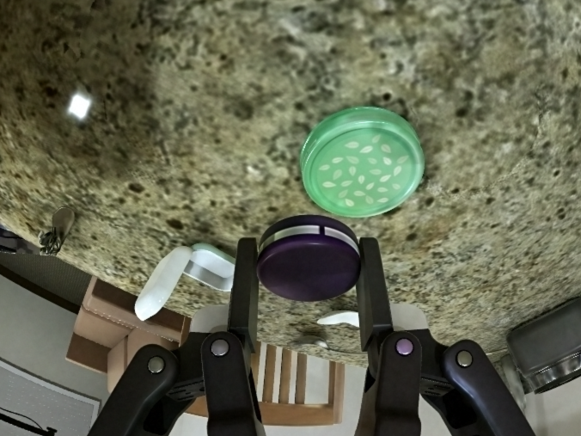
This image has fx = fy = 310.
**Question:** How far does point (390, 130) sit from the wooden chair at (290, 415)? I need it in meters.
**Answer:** approx 0.823m

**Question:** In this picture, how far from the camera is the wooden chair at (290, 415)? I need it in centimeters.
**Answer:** The depth is 72.8cm.

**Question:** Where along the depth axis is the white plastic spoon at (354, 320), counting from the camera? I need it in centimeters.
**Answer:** Its depth is about 32.4cm.

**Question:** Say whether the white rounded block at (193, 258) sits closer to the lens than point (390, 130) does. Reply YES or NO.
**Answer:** NO.

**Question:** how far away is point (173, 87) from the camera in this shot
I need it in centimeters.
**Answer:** It's about 14.3cm away.

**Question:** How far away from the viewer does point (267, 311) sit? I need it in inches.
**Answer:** That's 12.7in.

